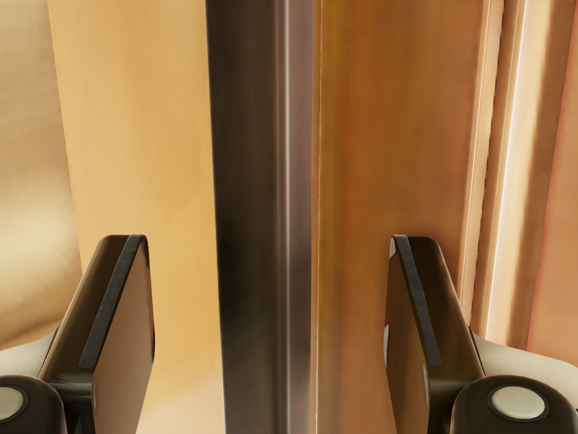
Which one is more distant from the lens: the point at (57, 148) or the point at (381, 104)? the point at (57, 148)
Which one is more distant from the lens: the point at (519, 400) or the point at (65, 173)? the point at (65, 173)
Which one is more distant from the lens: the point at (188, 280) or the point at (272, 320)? the point at (188, 280)
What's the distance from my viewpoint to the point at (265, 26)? 9.2 cm
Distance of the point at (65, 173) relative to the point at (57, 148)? 1.1 cm
